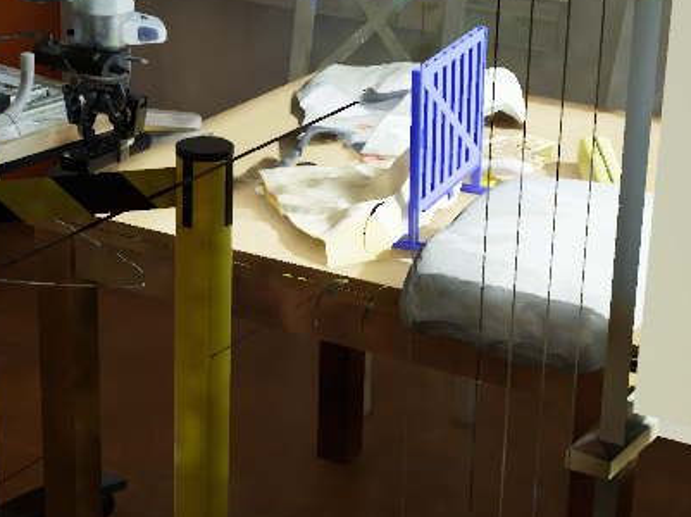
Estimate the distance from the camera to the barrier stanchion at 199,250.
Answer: 221 centimetres.
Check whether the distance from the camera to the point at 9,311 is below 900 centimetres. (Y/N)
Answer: Y.
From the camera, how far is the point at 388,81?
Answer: 323 centimetres.
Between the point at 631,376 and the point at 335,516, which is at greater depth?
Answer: The point at 335,516.
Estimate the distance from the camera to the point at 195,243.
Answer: 221 centimetres.
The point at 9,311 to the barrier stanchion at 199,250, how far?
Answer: 223 centimetres.
